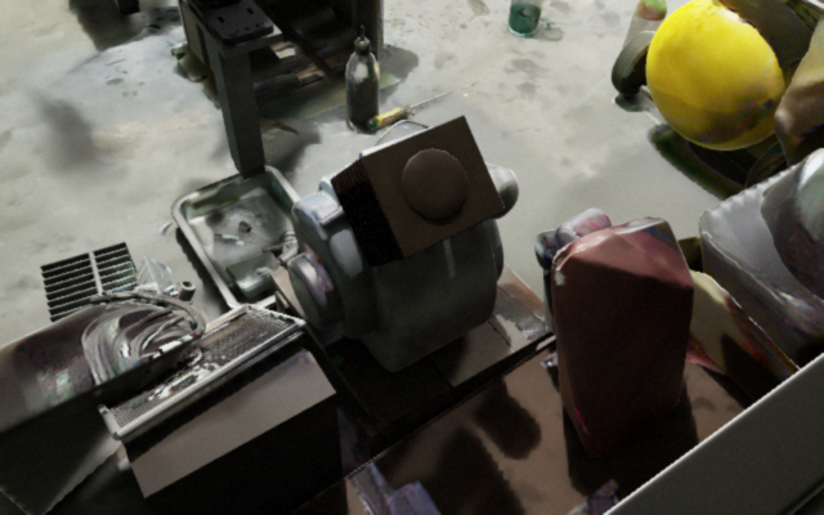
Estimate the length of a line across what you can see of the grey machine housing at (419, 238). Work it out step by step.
True size ≈ 28.2 cm
Opposite edges: (300, 305), (517, 185)
Size in pixels = √((517 - 300)² + (305 - 185)²) = 248 px
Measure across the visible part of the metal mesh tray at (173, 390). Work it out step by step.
True size ≈ 21.7 cm
Opposite edges: (105, 422), (280, 314)
Size in pixels = √((280 - 105)² + (422 - 314)²) = 206 px
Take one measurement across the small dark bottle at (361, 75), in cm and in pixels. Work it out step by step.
True size ≈ 5.8 cm
Opposite edges: (346, 75), (379, 75)
Size in pixels = 379 - 346 = 33 px
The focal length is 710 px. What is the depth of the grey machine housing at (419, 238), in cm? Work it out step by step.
Depth = focal length · true size / size in pixels = 710 · 28.2 / 248 = 80.7 cm
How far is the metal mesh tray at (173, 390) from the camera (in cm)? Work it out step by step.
Depth = focal length · true size / size in pixels = 710 · 21.7 / 206 = 74.8 cm
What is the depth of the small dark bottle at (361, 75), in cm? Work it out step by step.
Depth = focal length · true size / size in pixels = 710 · 5.8 / 33 = 124.8 cm
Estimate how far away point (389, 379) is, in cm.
87.2
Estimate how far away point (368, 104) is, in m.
1.28
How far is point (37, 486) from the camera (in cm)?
78.5
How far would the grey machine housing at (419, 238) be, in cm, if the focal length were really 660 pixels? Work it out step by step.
Depth = focal length · true size / size in pixels = 660 · 28.2 / 248 = 75.0 cm
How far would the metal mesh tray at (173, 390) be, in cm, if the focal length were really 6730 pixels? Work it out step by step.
Depth = focal length · true size / size in pixels = 6730 · 21.7 / 206 = 708.9 cm
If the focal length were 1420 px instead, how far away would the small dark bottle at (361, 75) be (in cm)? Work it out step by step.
Depth = focal length · true size / size in pixels = 1420 · 5.8 / 33 = 249.6 cm
